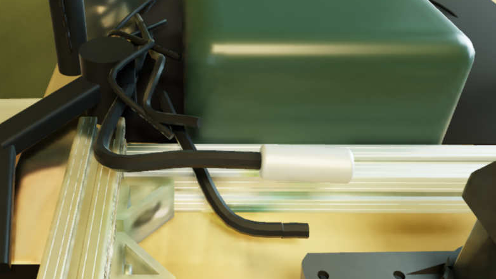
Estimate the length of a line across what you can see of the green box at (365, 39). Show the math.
Physical size ~ 20.4 cm
Opposite edges: (182, 39), (470, 40)
Size in the image = sqrt((470 - 182)**2 + (40 - 39)**2) = 288 px
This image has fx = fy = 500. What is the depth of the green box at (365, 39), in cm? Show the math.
Depth = focal length * physical size / size in the image = 500 * 20.4 / 288 = 35.4 cm
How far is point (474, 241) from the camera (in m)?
0.229
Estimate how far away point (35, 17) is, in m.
1.447
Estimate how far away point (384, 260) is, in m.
0.268
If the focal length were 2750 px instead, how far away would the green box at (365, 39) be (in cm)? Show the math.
Depth = focal length * physical size / size in the image = 2750 * 20.4 / 288 = 194.8 cm
